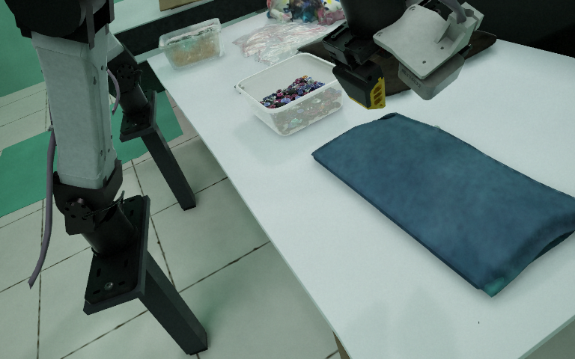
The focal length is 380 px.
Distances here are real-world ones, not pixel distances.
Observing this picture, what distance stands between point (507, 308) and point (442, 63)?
0.263 meters

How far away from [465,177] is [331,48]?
254 millimetres

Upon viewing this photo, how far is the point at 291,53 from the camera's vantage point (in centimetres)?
102.2

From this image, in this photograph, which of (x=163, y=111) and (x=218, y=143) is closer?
(x=218, y=143)

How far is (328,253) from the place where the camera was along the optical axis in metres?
0.503

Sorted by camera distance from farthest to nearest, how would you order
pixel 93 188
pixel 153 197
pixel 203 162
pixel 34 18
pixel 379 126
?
1. pixel 203 162
2. pixel 153 197
3. pixel 379 126
4. pixel 93 188
5. pixel 34 18

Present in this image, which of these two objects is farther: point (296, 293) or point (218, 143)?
point (296, 293)

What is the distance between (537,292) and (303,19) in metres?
1.019

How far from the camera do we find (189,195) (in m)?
1.114

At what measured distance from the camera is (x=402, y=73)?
0.346m

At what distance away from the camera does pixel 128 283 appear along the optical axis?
1.695 feet

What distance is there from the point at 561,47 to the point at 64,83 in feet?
3.254

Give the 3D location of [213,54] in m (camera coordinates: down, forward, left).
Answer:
(-0.368, 1.128, 0.220)

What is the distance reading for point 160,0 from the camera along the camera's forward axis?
1317mm

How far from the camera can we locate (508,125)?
0.613 m

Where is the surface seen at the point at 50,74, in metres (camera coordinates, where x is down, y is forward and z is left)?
(-0.106, 0.384, 0.238)

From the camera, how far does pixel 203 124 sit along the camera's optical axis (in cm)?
84.8
